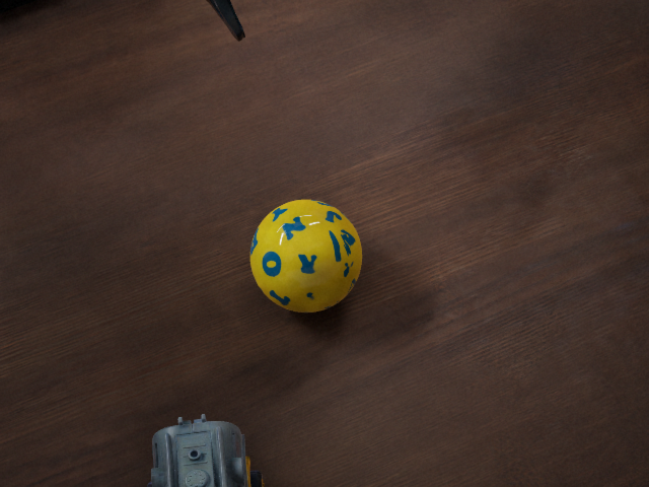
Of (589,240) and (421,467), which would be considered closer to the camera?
(421,467)

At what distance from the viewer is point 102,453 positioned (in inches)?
33.59

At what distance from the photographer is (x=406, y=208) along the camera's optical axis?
92.8 cm

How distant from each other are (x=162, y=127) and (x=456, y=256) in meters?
0.21

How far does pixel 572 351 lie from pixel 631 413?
5.0cm

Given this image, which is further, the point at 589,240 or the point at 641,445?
the point at 589,240

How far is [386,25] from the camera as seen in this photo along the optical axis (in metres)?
1.00

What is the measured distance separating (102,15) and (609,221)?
364 millimetres

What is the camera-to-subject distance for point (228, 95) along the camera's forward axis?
97.6 cm

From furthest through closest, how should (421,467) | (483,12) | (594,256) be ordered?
(483,12) → (594,256) → (421,467)

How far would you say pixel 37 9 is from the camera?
1.02 meters

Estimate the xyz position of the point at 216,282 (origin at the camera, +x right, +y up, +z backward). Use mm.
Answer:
(-65, -23, -907)

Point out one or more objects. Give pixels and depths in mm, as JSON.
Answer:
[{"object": "yellow ball", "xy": [309, 233], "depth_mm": 849}]

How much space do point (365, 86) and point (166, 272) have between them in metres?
0.18

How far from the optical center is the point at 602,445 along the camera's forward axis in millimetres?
845

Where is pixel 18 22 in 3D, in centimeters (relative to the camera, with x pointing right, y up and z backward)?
(-20.5, 14.8, -101.2)

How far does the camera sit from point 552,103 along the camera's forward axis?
0.96 meters

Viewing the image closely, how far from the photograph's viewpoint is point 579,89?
3.180 ft
